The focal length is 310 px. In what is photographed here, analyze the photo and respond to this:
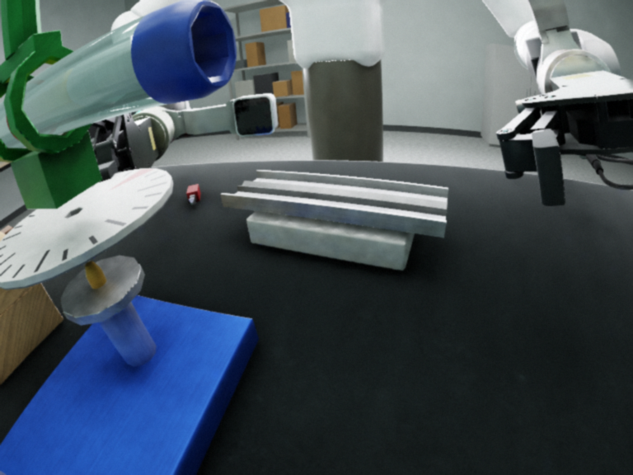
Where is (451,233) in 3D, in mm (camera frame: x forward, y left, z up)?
(261, -121, 3)

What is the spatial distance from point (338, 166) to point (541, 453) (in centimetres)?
40.0

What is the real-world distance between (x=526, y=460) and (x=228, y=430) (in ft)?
0.470

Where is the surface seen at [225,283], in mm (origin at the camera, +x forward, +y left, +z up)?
(225, 69, -34)

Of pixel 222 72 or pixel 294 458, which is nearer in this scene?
pixel 222 72

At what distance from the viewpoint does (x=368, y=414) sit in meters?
0.131

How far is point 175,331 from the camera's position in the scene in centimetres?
15.7

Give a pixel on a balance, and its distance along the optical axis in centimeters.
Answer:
[398, 211], 22.1 centimeters

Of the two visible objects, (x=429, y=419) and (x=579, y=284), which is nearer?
(x=429, y=419)

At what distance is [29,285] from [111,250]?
8.99 inches

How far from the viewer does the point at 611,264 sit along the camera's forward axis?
0.195 meters

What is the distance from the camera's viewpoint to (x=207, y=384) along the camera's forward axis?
127 mm

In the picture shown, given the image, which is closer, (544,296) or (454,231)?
(544,296)

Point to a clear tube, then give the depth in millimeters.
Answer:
(180, 31), 46 millimeters

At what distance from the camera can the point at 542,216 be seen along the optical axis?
27.6 cm

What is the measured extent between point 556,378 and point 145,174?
26.1cm

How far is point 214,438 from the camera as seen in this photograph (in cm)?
12.2

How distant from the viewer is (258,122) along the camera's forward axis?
0.984 feet

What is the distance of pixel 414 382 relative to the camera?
14.4 cm
